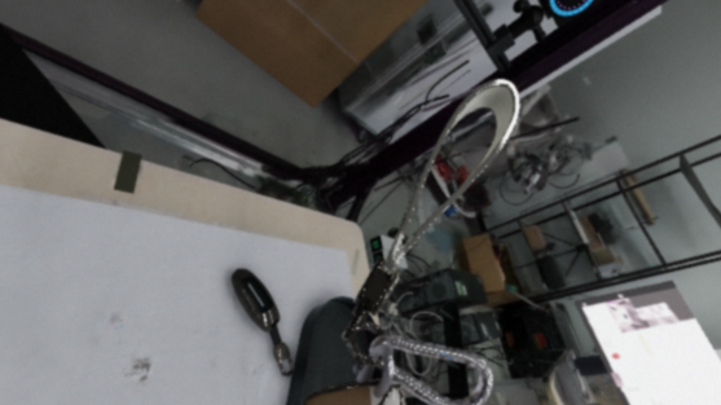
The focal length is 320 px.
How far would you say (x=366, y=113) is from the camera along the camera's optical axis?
6.553 ft

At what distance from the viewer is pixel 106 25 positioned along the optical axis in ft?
3.901

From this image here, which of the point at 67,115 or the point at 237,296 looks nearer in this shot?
the point at 237,296

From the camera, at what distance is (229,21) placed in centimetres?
157.6

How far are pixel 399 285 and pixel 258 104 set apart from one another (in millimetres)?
1208

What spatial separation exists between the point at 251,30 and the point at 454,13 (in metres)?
0.961

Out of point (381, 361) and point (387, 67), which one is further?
point (387, 67)

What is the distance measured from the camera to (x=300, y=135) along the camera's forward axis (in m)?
1.764

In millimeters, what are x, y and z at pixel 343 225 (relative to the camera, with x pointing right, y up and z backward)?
(-38, -54, -681)

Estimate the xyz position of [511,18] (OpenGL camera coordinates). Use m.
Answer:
(0.695, 0.836, -1.559)

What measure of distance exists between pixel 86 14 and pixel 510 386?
2358 mm

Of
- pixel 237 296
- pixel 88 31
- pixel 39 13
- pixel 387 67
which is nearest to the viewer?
pixel 237 296

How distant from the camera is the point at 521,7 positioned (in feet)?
3.283

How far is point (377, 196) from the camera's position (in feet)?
6.859

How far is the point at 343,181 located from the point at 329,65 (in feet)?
2.158

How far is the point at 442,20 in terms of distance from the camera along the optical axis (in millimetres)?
1585

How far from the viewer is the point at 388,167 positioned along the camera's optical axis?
57.12 inches

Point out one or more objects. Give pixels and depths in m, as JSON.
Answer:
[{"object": "dark key fob", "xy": [247, 287], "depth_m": 0.410}]
